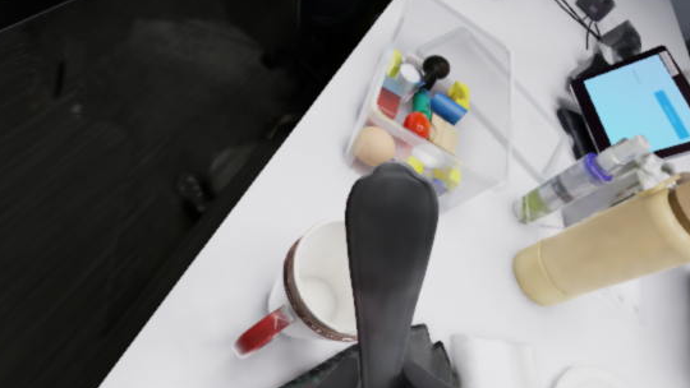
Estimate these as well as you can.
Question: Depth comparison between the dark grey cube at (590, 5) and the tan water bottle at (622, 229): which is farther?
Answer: the dark grey cube

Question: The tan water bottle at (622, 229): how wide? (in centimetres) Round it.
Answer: 9 cm

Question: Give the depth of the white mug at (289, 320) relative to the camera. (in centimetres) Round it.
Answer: 27 cm

